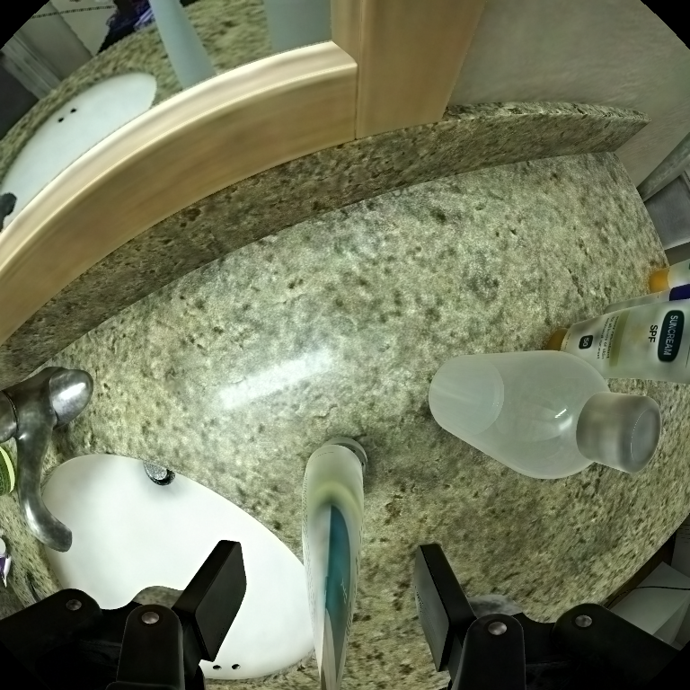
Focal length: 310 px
**Can you tell how far the faucet at (42, 407) is from the camera? [cm] Round it.**
19 centimeters

**What's the depth to the point at (198, 124)? [cm] Round it.**
10 centimeters

**What's the distance to the translucent plastic bottle at (488, 391) from the camera position? [cm] Round it.**
13 centimeters

